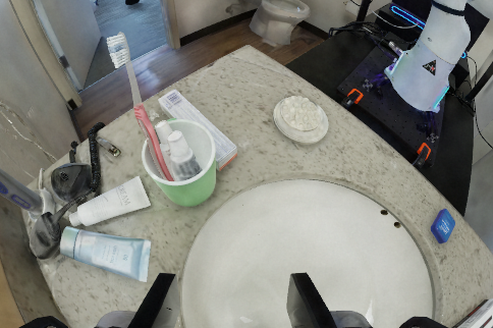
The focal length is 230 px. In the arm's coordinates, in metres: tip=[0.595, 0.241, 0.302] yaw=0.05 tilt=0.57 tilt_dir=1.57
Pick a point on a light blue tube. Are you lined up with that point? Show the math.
Light blue tube: pixel (117, 249)
Where the gripper would land: (228, 276)
Error right in the picture ≈ -0.133 m
Error up in the picture ≈ 0.023 m
Picture right, in the arm's axes = (cos(yaw), sin(yaw)) = (cos(0.05), sin(0.05)) = (0.999, 0.050)
Picture up, in the arm's axes = (-sin(yaw), cos(yaw)) = (-0.050, 0.999)
Move = error right × picture right + error up × picture up = -0.133 × (0.999, 0.050) + 0.023 × (-0.050, 0.999) = (-0.134, 0.016) m
Goal = tip + move = (0.595, 0.241) + (-0.134, 0.016) = (0.461, 0.257) m
Length of the move = √((-0.134)² + 0.016²) = 0.135 m
Lined up (within 0.02 m)? 0.135 ≥ 0.02, so no
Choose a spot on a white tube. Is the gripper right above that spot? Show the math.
White tube: pixel (89, 211)
Where the gripper would land: (228, 276)
Error right in the picture ≈ -0.174 m
Error up in the picture ≈ 0.062 m
Picture right, in the arm's axes = (cos(yaw), sin(yaw)) = (cos(0.05), sin(0.05)) = (0.999, 0.050)
Picture up, in the arm's axes = (-sin(yaw), cos(yaw)) = (-0.050, 0.999)
Move = error right × picture right + error up × picture up = -0.174 × (0.999, 0.050) + 0.062 × (-0.050, 0.999) = (-0.177, 0.053) m
Goal = tip + move = (0.595, 0.241) + (-0.177, 0.053) = (0.418, 0.294) m
Length of the move = √((-0.177)² + 0.053²) = 0.185 m
Lined up (within 0.02 m)? 0.185 ≥ 0.02, so no
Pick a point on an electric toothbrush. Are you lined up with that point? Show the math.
Electric toothbrush: pixel (3, 188)
Where the gripper would land: (228, 276)
Error right in the picture ≈ -0.269 m
Error up in the picture ≈ 0.049 m
Picture right, in the arm's axes = (cos(yaw), sin(yaw)) = (cos(0.05), sin(0.05)) = (0.999, 0.050)
Picture up, in the arm's axes = (-sin(yaw), cos(yaw)) = (-0.050, 0.999)
Move = error right × picture right + error up × picture up = -0.269 × (0.999, 0.050) + 0.049 × (-0.050, 0.999) = (-0.271, 0.036) m
Goal = tip + move = (0.595, 0.241) + (-0.271, 0.036) = (0.324, 0.277) m
Length of the move = √((-0.271)² + 0.036²) = 0.273 m
Lined up (within 0.02 m)? 0.273 ≥ 0.02, so no
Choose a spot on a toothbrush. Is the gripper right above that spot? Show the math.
Toothbrush: pixel (121, 48)
Where the gripper would land: (228, 276)
Error right in the picture ≈ -0.091 m
Error up in the picture ≈ 0.159 m
Picture right, in the arm's axes = (cos(yaw), sin(yaw)) = (cos(0.05), sin(0.05)) = (0.999, 0.050)
Picture up, in the arm's axes = (-sin(yaw), cos(yaw)) = (-0.050, 0.999)
Move = error right × picture right + error up × picture up = -0.091 × (0.999, 0.050) + 0.159 × (-0.050, 0.999) = (-0.099, 0.154) m
Goal = tip + move = (0.595, 0.241) + (-0.099, 0.154) = (0.496, 0.395) m
Length of the move = √((-0.099)² + 0.154²) = 0.183 m
Lined up (within 0.02 m)? 0.183 ≥ 0.02, so no
